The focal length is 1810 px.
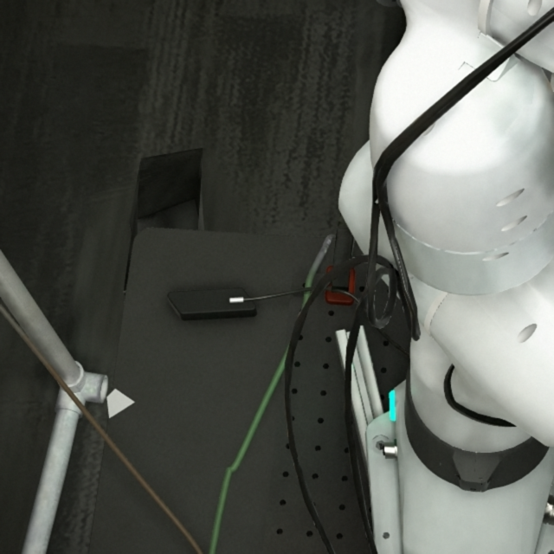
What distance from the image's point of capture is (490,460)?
1356mm

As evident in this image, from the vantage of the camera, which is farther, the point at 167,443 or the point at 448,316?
the point at 167,443

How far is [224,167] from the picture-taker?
2707 millimetres

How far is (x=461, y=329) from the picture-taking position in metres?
1.16

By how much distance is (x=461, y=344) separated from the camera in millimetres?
1165

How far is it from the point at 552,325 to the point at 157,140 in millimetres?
1661

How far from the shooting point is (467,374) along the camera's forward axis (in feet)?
3.87

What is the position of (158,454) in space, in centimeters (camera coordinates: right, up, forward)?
(-10.3, -15.4, 157.5)

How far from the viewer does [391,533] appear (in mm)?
1471

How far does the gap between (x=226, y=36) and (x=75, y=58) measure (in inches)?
9.32

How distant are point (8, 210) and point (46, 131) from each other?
0.469 feet

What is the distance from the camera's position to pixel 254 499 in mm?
1552

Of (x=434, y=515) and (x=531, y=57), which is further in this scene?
(x=434, y=515)

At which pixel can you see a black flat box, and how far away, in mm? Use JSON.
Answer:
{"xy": [212, 309], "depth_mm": 1609}

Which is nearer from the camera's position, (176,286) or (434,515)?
(434,515)

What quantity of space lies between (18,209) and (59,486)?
45.4cm

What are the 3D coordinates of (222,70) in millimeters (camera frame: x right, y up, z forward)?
(-85, 317, 2778)

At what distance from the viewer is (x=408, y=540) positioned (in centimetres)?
141.2
